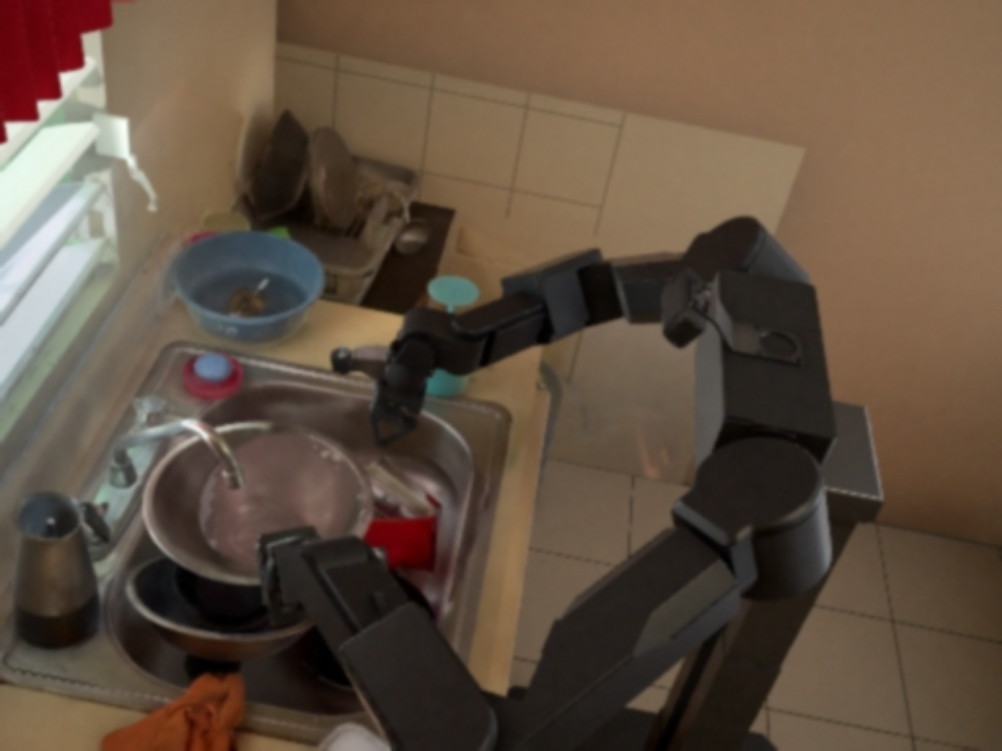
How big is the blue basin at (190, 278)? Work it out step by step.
Physical size ≈ 23.2 cm
Edges: (172, 288), (324, 288)
Apparent size = 324 - 172 = 152 px
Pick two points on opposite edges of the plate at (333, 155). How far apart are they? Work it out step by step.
Physical size ≈ 21.3 cm
Edges: (326, 125), (343, 228)
Apparent size = sqrt((343 - 326)^2 + (228 - 125)^2) = 104 px
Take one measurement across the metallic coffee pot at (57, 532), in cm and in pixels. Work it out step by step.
Physical size ≈ 14.5 cm
Edges: (60, 492), (60, 616)
Apparent size = 616 - 492 = 124 px
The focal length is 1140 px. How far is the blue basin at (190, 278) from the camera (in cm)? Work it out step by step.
Depth = focal length * physical size / apparent size = 1140 * 23.2 / 152 = 174.0 cm
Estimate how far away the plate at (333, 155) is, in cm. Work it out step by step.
Depth = focal length * physical size / apparent size = 1140 * 21.3 / 104 = 233.5 cm
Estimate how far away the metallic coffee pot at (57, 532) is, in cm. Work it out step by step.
Depth = focal length * physical size / apparent size = 1140 * 14.5 / 124 = 133.3 cm
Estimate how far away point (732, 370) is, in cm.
116.4
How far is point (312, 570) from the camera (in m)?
1.102
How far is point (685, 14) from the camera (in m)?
2.189
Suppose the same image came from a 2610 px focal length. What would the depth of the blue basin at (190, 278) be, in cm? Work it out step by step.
Depth = focal length * physical size / apparent size = 2610 * 23.2 / 152 = 398.4 cm
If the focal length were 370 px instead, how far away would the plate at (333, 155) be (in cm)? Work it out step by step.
Depth = focal length * physical size / apparent size = 370 * 21.3 / 104 = 75.8 cm
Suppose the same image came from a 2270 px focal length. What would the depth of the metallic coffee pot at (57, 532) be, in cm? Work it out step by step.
Depth = focal length * physical size / apparent size = 2270 * 14.5 / 124 = 265.4 cm
